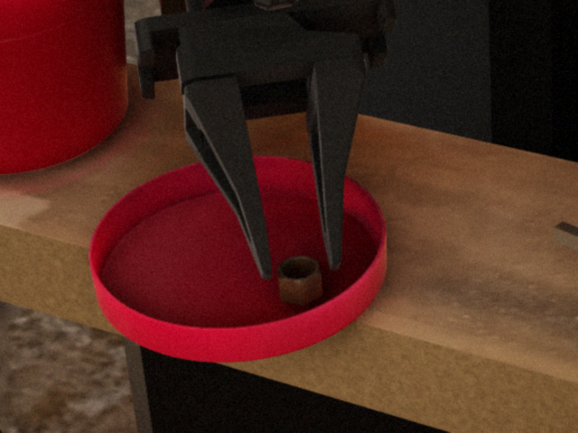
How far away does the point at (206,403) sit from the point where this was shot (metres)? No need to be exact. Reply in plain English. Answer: It's 1.6m away.
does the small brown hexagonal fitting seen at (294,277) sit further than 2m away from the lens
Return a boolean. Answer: false
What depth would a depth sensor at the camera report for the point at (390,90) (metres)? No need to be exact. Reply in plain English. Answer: Around 1.8m.
